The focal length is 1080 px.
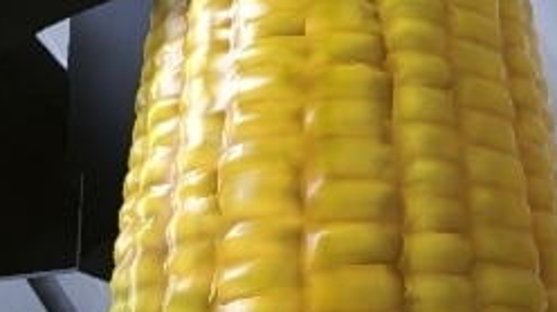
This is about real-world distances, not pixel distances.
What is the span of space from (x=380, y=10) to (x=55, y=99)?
0.100 meters

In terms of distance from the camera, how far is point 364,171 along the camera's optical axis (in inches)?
4.17

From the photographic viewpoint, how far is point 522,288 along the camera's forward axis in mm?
106

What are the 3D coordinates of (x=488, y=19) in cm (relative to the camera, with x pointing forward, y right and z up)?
(12.0, 2.4, 1.5)

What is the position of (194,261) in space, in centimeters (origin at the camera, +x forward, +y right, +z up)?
(10.8, -0.8, -1.0)

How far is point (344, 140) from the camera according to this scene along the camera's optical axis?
10.8 cm

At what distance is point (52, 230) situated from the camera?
206 millimetres

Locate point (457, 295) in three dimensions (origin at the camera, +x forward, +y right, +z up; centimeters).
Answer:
(10.2, 1.7, -1.3)

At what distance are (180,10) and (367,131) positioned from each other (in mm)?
31

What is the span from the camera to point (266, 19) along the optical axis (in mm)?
115

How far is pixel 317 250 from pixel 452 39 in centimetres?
3.0

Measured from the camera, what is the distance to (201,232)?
109mm

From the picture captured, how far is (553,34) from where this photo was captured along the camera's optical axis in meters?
0.658

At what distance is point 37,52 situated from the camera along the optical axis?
0.214 m

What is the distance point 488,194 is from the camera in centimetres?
10.9
